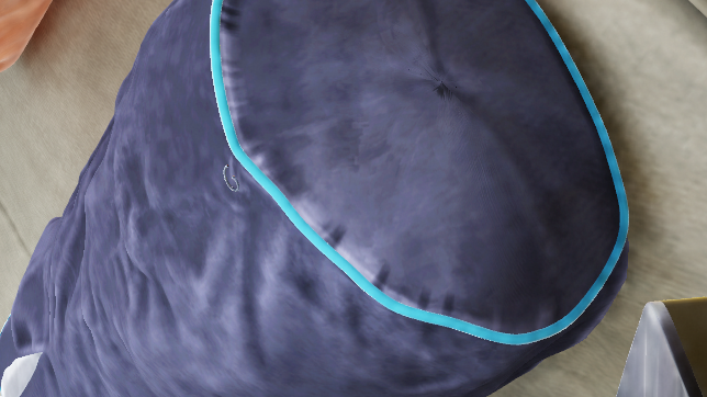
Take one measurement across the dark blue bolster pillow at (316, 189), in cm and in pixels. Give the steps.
Actual size ≈ 20.7 cm
Opposite edges: (74, 189), (624, 189)
Size in pixels = 624 - 74 = 550 px
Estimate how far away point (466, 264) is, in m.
0.322
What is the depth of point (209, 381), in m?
0.385
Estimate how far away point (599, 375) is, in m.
0.446
